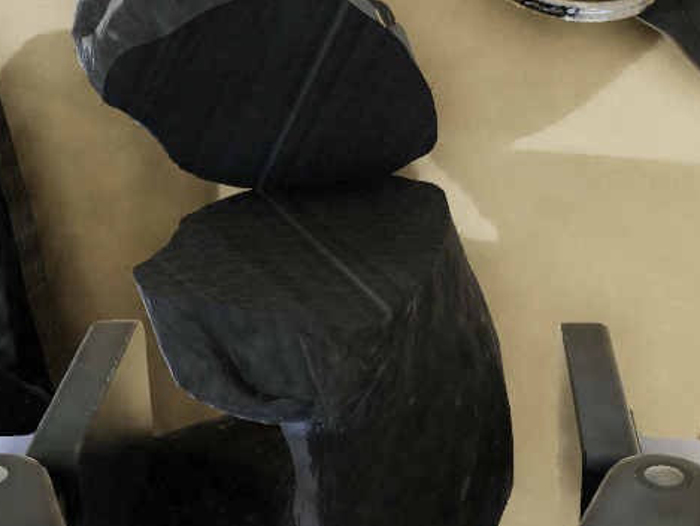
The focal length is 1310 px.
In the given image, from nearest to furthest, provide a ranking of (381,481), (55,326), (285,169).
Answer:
(381,481), (285,169), (55,326)

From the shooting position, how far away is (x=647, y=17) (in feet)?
0.679

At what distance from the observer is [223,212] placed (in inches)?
7.08

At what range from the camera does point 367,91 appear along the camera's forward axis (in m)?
0.173

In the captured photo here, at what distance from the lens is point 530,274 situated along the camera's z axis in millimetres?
221

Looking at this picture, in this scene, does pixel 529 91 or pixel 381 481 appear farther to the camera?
pixel 529 91

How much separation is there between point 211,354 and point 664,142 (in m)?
0.103

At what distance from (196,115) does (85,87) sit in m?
0.056

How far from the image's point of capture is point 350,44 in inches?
6.29

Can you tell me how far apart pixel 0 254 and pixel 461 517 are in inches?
3.04

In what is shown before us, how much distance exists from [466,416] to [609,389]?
0.062ft

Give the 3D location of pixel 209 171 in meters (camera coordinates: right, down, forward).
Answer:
(-0.019, -0.013, 0.181)

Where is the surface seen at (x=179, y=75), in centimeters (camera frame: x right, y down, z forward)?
(-2.0, -2.2, 15.5)

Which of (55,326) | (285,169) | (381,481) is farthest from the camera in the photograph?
(55,326)

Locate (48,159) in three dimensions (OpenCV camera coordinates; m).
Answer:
(-0.049, -0.017, 0.217)

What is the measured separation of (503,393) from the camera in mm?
176

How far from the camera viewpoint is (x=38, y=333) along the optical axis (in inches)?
7.74

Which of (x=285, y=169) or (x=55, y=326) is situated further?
(x=55, y=326)

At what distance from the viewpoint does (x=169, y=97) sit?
15.9cm

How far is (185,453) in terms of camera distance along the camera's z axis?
0.189 meters

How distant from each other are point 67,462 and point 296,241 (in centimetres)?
4.3

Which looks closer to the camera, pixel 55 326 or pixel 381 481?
pixel 381 481

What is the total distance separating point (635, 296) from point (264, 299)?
0.094 metres
